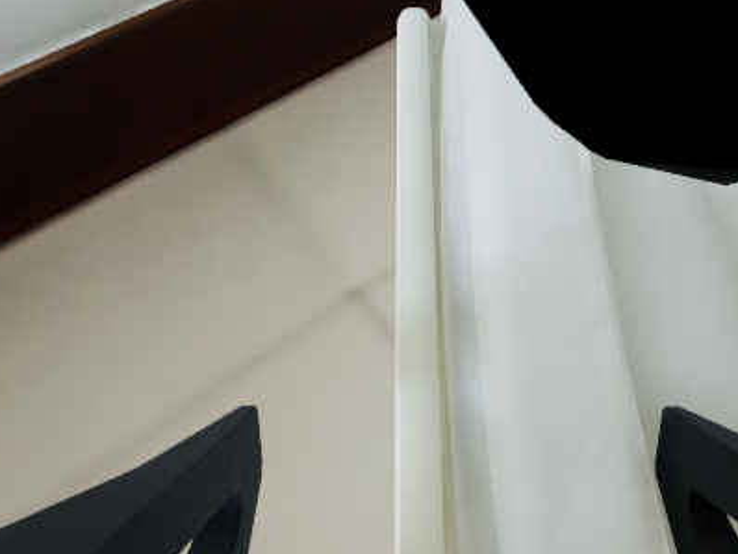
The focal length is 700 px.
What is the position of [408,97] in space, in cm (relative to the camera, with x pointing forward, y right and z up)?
(16.4, 1.0, 4.3)

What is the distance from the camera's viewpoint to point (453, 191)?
0.487ft

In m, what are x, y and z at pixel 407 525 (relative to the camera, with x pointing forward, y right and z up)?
(0.118, 0.007, -0.040)

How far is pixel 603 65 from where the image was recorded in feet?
0.058

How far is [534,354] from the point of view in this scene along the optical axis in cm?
12.5

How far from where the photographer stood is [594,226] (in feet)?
0.471

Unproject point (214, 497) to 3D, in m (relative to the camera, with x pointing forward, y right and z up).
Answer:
(0.102, -0.021, -0.030)

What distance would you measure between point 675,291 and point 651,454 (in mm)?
36

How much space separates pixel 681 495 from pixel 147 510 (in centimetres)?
8.3

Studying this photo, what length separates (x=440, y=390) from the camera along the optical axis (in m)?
0.130

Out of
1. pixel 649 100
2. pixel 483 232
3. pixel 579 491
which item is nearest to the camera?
pixel 649 100

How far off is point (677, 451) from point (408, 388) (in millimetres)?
47

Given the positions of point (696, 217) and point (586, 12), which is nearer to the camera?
point (586, 12)

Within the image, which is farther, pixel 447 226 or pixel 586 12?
pixel 447 226

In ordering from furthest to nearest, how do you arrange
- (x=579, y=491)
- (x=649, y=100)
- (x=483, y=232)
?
(x=483, y=232), (x=579, y=491), (x=649, y=100)

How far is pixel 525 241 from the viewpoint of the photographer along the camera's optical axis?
0.136 meters

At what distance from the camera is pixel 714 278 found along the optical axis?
0.476 ft

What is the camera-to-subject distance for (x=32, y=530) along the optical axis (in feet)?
0.244

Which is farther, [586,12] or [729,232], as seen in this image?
[729,232]

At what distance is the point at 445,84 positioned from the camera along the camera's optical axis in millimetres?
171

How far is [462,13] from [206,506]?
0.131 m

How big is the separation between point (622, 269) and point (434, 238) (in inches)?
1.63

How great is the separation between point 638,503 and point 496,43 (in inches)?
4.38
